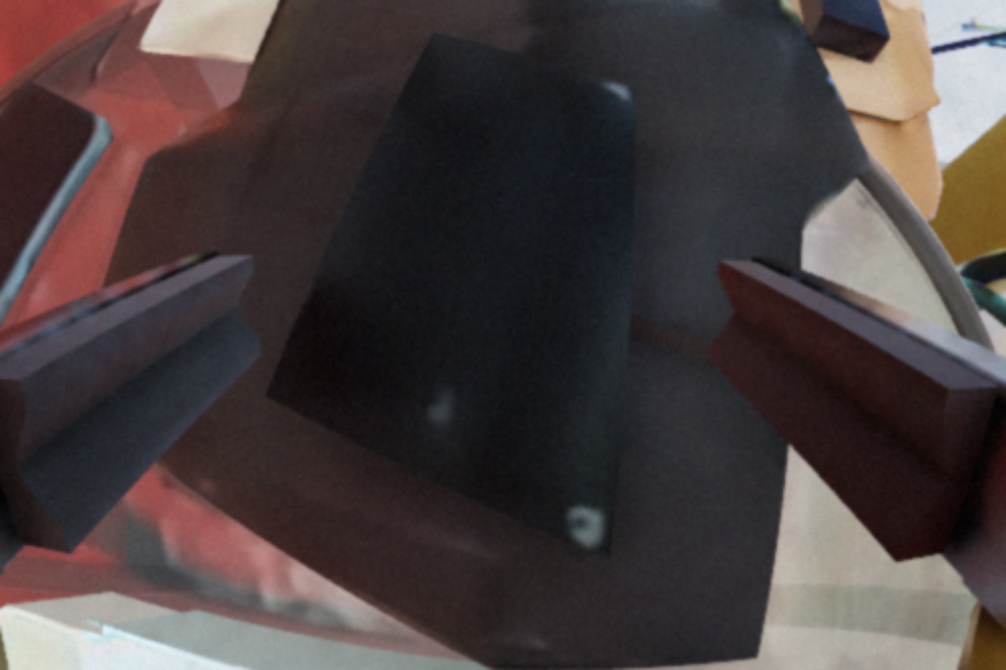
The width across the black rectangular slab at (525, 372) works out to 0.072 metres.
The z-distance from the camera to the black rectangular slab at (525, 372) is 0.131 metres.
